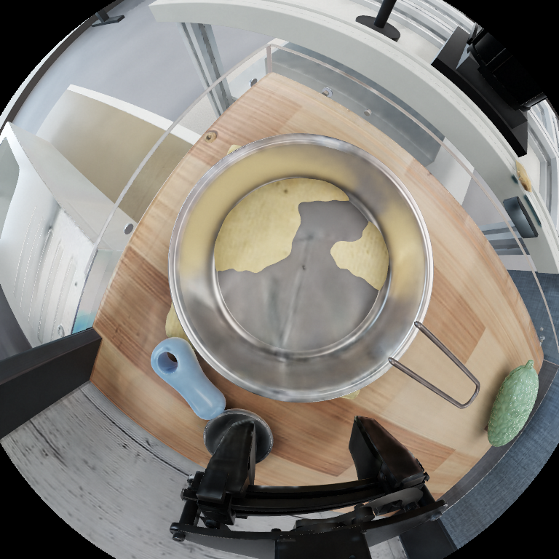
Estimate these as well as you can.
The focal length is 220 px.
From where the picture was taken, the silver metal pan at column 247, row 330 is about 10 cm away.
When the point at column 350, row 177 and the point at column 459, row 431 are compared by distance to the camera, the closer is the point at column 350, row 177.
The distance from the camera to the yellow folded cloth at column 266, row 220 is 10 cm.
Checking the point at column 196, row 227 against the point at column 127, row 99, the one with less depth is the point at column 196, row 227.
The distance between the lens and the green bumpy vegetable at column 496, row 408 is 10 cm.
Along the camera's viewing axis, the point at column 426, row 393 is 11 cm out.
